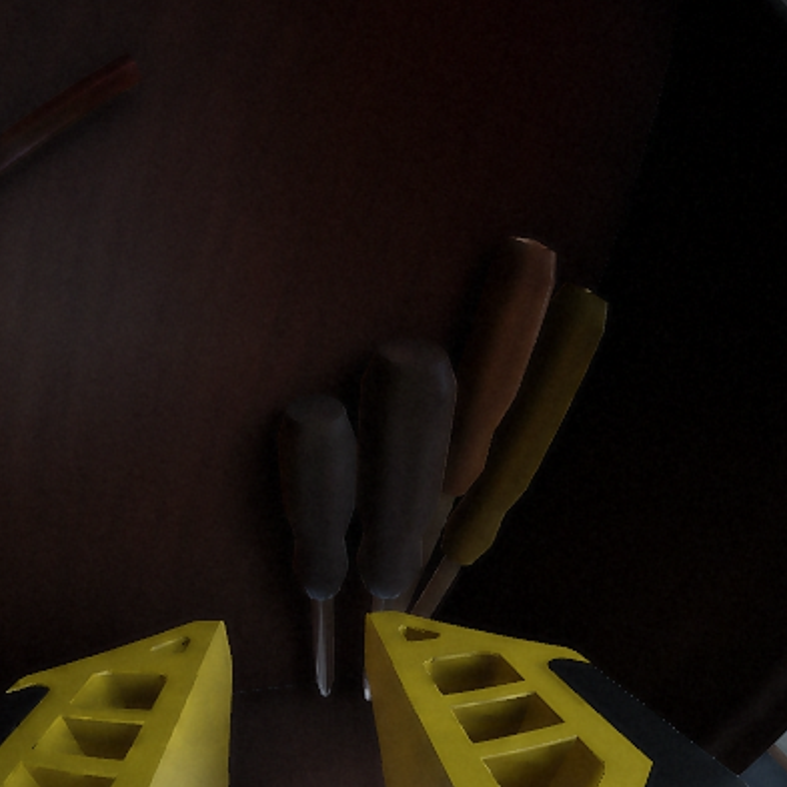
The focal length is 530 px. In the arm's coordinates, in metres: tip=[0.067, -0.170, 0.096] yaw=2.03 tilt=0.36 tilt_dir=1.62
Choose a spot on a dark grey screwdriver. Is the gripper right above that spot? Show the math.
Dark grey screwdriver: pixel (327, 491)
Spot straight below the gripper: (238, 515)
Gap right in the picture ≈ 0.016 m
Gap up in the picture ≈ 0.013 m
Picture right, in the arm's axes = (cos(yaw), sin(yaw)) = (cos(2.03), sin(2.03)) = (-0.443, 0.896)
Picture up, in the arm's axes = (-sin(yaw), cos(yaw)) = (-0.896, -0.443)
Move = gap right × picture right + gap up × picture up = 0.016 × (-0.443, 0.896) + 0.013 × (-0.896, -0.443) = (-0.019, 0.009) m
Target = tip + move = (0.067, -0.170) + (-0.019, 0.009) = (0.048, -0.161) m
Distance to move = √((-0.019)² + 0.009²) = 0.021 m
Lined up (within 0.02 m)? 0.021 ≥ 0.02, so no
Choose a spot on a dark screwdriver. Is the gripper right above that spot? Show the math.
Dark screwdriver: pixel (397, 487)
Spot straight below the gripper: (238, 515)
Gap right in the picture ≈ 0.030 m
Gap up in the picture ≈ 0.012 m
Picture right, in the arm's axes = (cos(yaw), sin(yaw)) = (cos(2.03), sin(2.03)) = (-0.443, 0.896)
Picture up, in the arm's axes = (-sin(yaw), cos(yaw)) = (-0.896, -0.443)
Move = gap right × picture right + gap up × picture up = 0.030 × (-0.443, 0.896) + 0.012 × (-0.896, -0.443) = (-0.024, 0.022) m
Target = tip + move = (0.067, -0.170) + (-0.024, 0.022) = (0.043, -0.148) m
Distance to move = √((-0.024)² + 0.022²) = 0.033 m
Lined up (within 0.02 m)? 0.033 ≥ 0.02, so no
